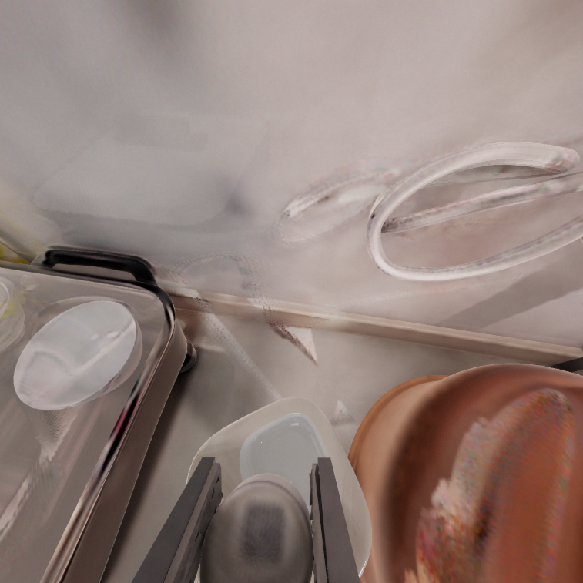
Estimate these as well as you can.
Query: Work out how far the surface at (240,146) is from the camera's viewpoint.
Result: The depth is 14.8 centimetres.
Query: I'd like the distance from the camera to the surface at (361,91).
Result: 11.2 centimetres from the camera.
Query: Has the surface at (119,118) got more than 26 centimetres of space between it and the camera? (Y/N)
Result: N
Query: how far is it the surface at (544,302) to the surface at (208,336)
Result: roughly 40.1 centimetres
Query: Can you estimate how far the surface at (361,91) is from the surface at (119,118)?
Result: roughly 14.9 centimetres
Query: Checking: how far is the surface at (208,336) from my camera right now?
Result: I'd say 35.7 centimetres.
